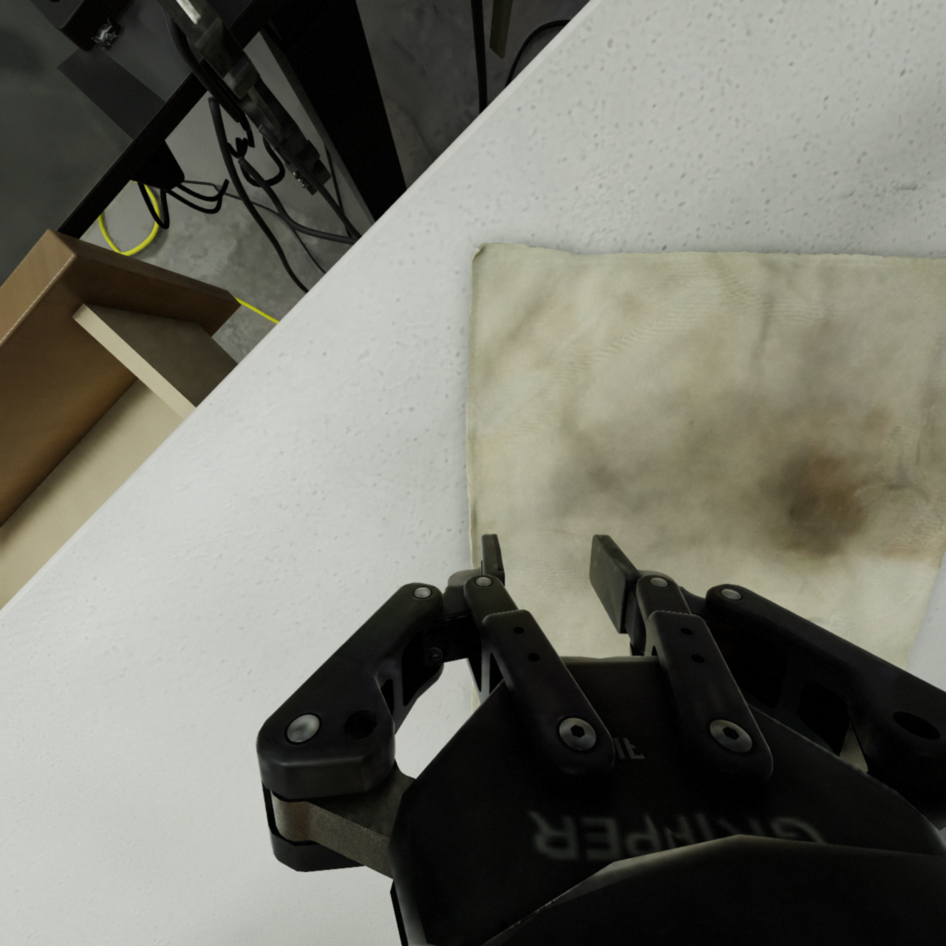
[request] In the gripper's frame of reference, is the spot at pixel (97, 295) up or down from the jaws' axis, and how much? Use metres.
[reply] 0.120 up
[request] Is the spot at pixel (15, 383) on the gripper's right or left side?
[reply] left
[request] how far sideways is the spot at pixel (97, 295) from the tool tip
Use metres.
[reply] 0.264 to the left
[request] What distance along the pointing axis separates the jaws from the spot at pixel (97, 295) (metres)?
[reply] 0.112
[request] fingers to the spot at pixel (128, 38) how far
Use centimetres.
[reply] 35.0
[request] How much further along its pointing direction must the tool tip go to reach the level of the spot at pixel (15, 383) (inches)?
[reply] 4.1
